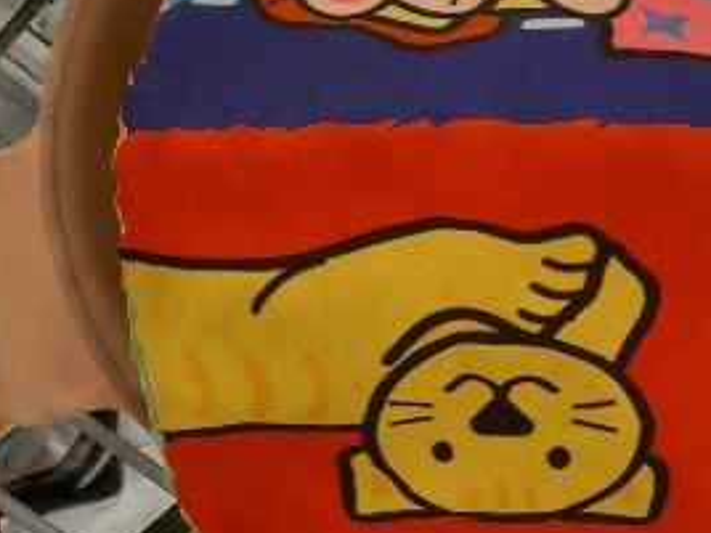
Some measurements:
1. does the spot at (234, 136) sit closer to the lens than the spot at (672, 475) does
yes
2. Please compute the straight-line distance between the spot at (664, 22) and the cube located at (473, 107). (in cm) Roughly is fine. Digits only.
3
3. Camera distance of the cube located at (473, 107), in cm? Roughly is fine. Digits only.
15
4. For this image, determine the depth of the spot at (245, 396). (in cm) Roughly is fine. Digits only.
17
